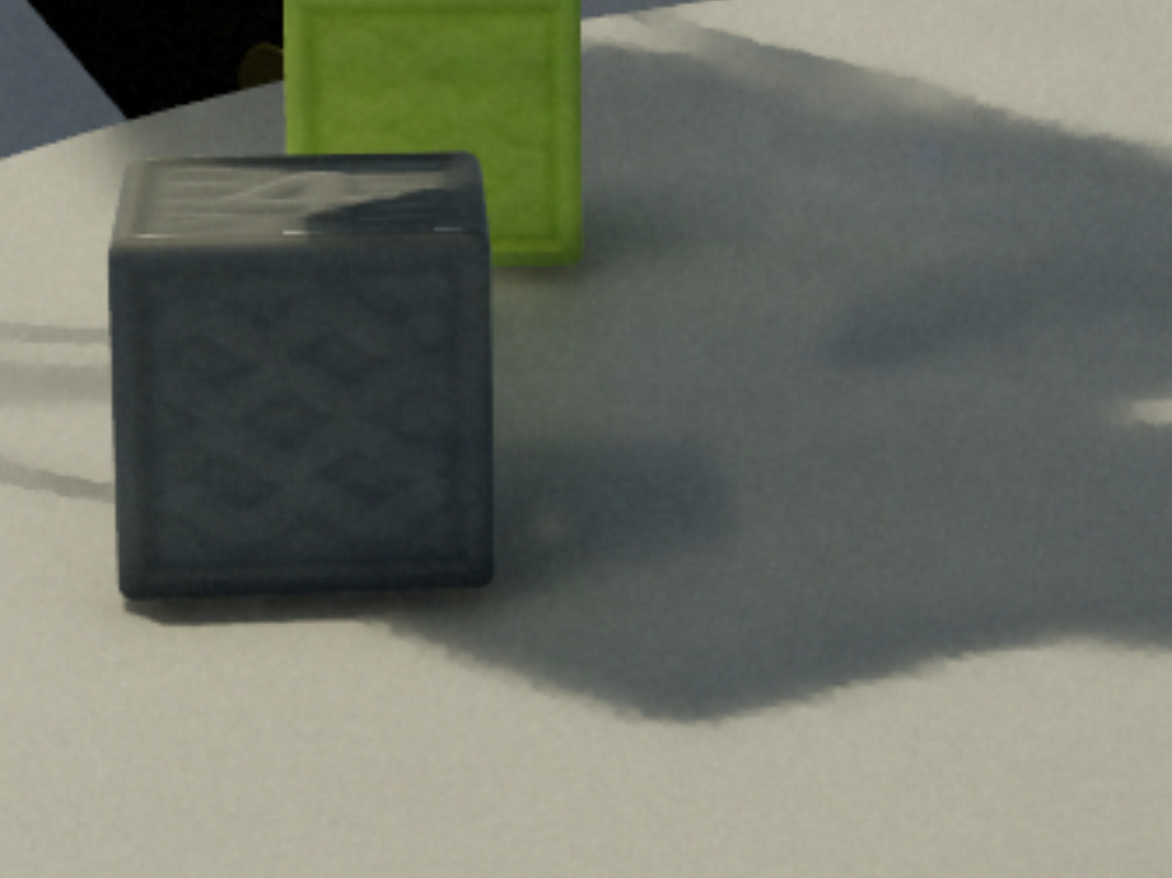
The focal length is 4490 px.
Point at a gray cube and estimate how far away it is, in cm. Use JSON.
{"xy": [299, 330], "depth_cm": 64.1}
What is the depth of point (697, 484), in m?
0.709
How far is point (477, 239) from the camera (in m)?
0.643
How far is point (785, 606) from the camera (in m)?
0.652
